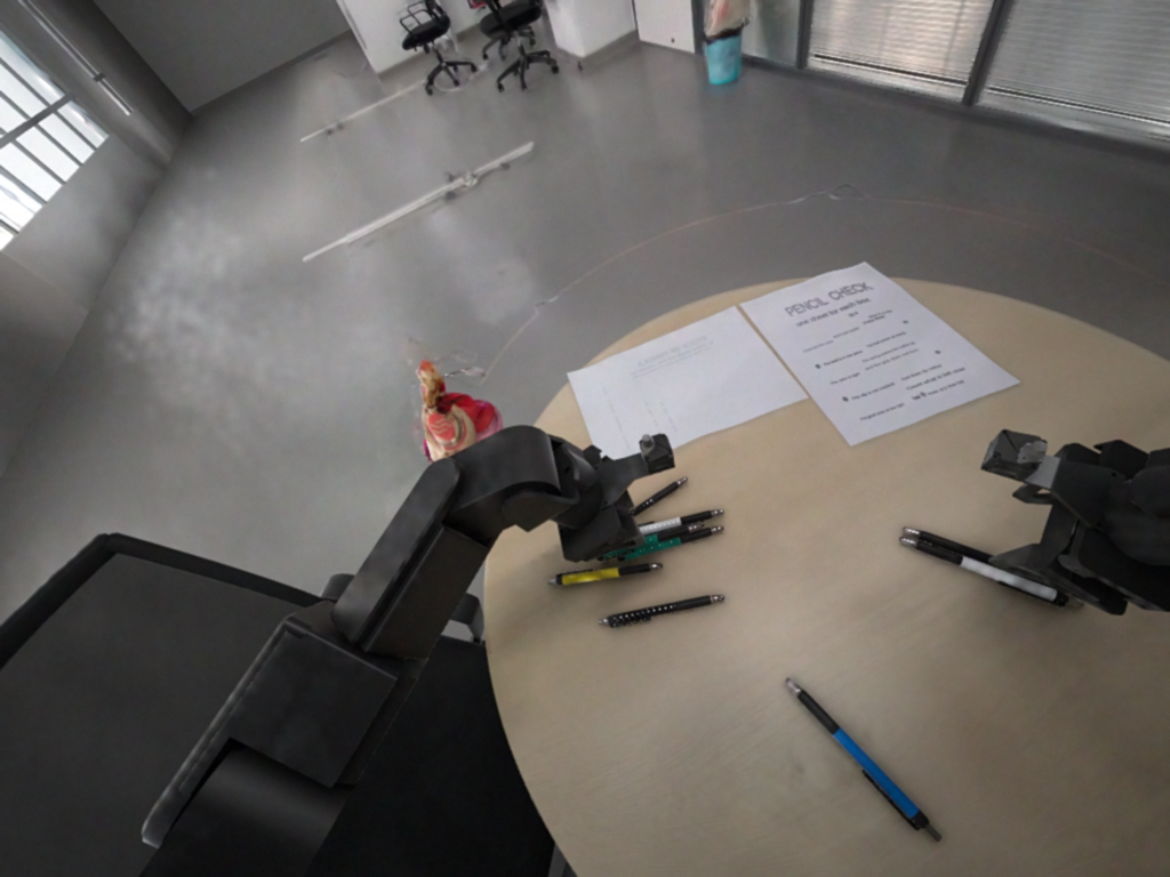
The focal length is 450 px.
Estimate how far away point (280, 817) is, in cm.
29.4
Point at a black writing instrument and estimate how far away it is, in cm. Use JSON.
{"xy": [642, 614], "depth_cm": 50.5}
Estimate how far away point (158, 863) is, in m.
0.27
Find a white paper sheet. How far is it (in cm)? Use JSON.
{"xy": [690, 395], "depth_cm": 66.9}
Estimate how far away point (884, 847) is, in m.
0.36
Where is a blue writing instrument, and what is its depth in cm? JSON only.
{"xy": [846, 742], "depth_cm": 39.6}
